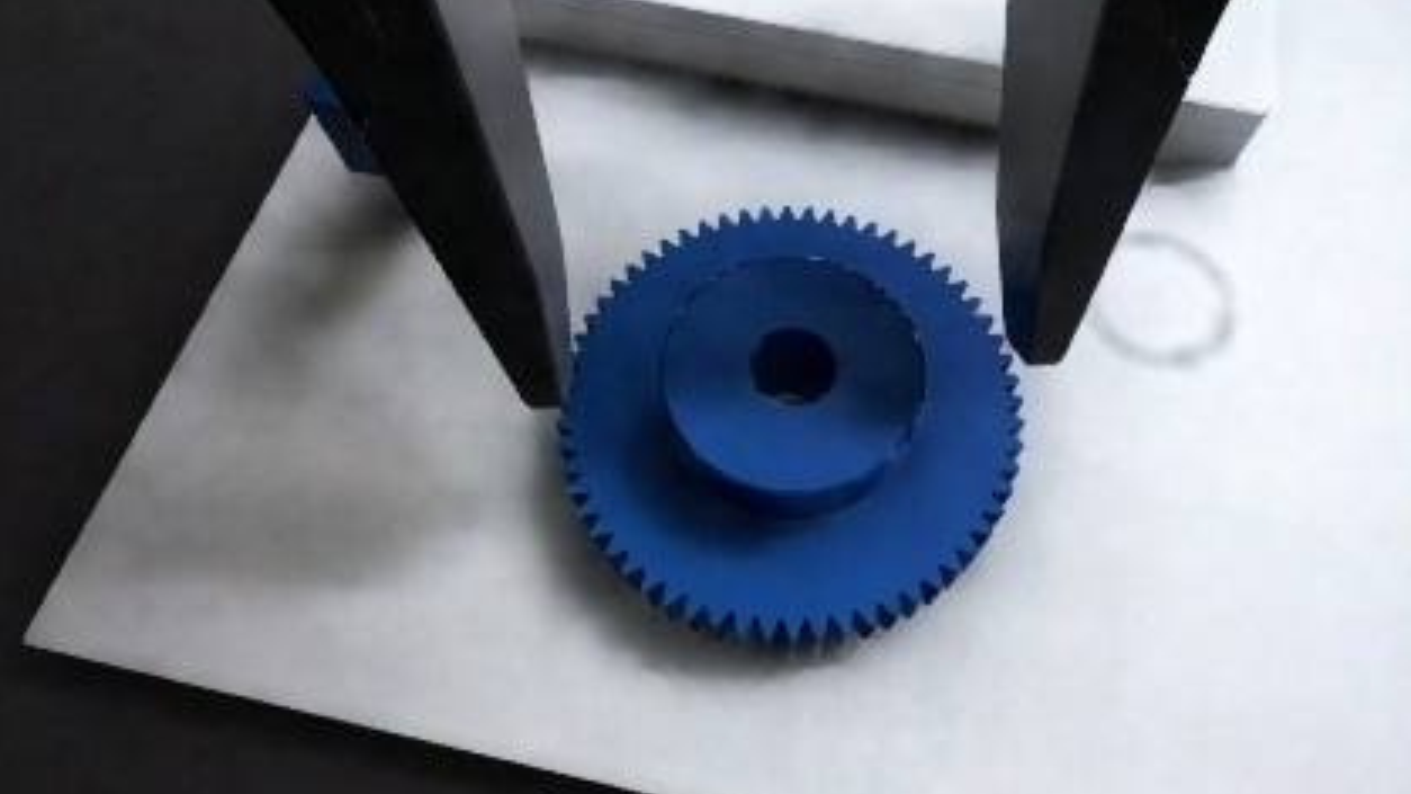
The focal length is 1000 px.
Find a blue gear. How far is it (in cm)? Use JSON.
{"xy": [720, 488], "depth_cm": 12.3}
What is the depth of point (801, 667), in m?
0.129
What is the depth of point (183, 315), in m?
0.155
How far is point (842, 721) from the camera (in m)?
0.126
